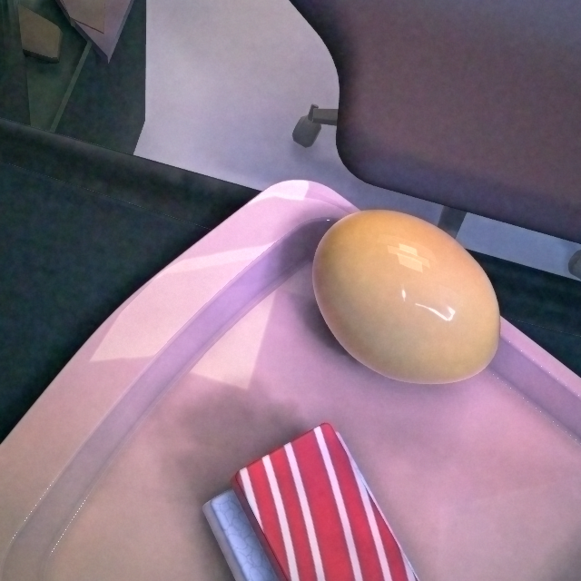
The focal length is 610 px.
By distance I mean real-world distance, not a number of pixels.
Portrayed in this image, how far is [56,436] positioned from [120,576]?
3.7cm

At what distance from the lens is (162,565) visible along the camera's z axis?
15.1 cm

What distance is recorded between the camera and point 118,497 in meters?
0.155

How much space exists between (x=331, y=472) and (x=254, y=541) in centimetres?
2.4

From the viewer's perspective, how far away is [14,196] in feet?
0.598

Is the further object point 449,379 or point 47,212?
point 47,212

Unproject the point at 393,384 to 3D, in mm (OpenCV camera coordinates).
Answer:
(31, 28, 183)

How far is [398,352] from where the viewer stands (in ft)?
0.505

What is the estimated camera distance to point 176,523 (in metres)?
0.155

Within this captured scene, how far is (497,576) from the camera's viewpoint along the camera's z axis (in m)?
0.168

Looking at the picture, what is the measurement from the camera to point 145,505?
15.5 cm

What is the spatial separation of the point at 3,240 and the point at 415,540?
145 millimetres

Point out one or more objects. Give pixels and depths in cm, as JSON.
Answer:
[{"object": "egg", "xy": [376, 295], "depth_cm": 15.1}]

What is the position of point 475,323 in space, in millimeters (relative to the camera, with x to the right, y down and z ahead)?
(46, 8, 152)

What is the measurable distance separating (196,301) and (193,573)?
0.229ft

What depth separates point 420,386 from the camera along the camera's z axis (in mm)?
185

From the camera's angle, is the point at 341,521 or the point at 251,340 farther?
the point at 251,340
